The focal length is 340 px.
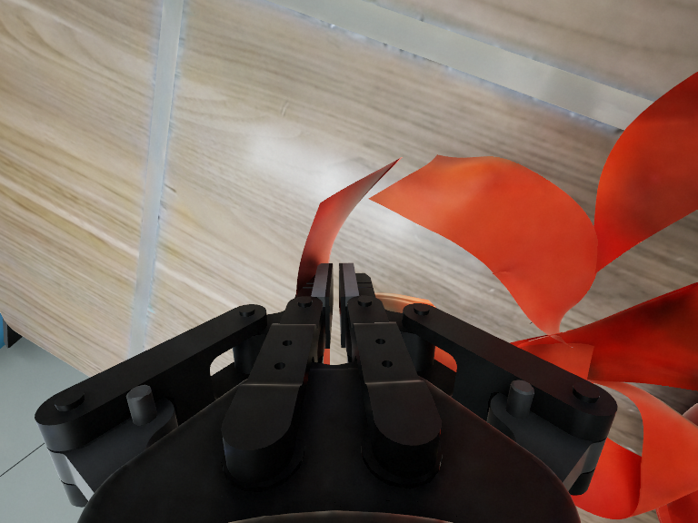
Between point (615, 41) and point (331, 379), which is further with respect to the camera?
point (615, 41)

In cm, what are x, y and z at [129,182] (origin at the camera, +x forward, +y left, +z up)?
(30.8, 19.7, 7.0)

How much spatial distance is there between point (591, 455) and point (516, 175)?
88 mm

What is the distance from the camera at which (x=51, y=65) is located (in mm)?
290

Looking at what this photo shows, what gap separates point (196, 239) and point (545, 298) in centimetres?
27.7

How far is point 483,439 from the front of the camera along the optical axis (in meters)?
0.067

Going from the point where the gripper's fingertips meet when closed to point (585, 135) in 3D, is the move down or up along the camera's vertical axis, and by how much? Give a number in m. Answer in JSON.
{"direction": "up", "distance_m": 0.083}

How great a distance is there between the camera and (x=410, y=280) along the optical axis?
0.258 meters

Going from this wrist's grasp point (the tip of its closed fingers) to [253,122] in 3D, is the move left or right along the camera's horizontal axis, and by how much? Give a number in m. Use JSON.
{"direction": "left", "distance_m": 0.064}

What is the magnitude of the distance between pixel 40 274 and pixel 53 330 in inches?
3.14

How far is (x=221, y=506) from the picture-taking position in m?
0.055

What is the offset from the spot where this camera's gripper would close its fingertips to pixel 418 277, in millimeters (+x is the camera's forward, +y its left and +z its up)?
(100, -57, 0)

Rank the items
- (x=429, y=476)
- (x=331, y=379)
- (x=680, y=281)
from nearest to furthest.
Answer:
1. (x=429, y=476)
2. (x=331, y=379)
3. (x=680, y=281)

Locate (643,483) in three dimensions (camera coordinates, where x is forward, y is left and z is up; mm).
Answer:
(118, -101, -76)

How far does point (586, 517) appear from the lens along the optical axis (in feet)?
0.932

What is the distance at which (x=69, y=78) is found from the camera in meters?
0.289

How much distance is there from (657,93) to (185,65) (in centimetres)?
29.5

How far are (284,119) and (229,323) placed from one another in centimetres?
18.4

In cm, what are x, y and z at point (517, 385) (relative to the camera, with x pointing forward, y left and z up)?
(8.0, -3.9, -2.9)

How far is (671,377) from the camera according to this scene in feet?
0.450

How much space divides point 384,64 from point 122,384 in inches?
8.44

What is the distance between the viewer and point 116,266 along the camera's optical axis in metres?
0.352

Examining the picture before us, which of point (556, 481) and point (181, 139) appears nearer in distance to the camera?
point (556, 481)

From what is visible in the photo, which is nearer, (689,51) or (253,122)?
(689,51)

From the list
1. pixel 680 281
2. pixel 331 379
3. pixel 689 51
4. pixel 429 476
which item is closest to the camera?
pixel 429 476

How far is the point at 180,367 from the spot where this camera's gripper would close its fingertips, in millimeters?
79

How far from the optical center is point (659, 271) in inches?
8.14
